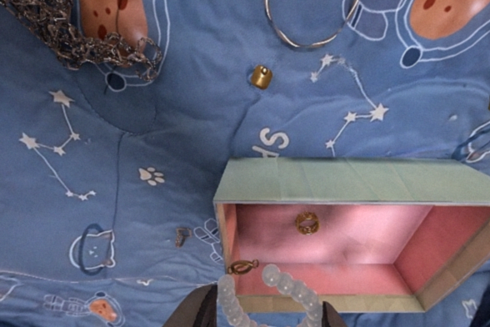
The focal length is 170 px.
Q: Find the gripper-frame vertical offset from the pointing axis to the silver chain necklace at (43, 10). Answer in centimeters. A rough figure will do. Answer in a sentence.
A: In the gripper's own frame, the vertical correction needed to align with the silver chain necklace at (43, 10) is 17 cm up.
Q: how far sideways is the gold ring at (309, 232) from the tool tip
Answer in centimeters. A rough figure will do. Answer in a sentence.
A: Lining my fingers up with the gold ring at (309, 232) takes a sideways move of 4 cm right.
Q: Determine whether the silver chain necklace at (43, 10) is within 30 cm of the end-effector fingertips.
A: Yes
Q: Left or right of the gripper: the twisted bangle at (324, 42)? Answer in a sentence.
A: The lateral correction needed for the twisted bangle at (324, 42) is to the right.
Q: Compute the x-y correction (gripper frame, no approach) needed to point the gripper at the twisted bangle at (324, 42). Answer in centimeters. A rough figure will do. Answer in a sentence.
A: Aligning the claw with the twisted bangle at (324, 42) in the gripper frame takes 3 cm right and 16 cm up.
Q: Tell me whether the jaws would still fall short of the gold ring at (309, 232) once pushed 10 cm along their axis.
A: No
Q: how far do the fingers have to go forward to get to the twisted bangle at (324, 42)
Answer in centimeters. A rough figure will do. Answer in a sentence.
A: The approach-axis offset between the TCP and the twisted bangle at (324, 42) is 2 cm.
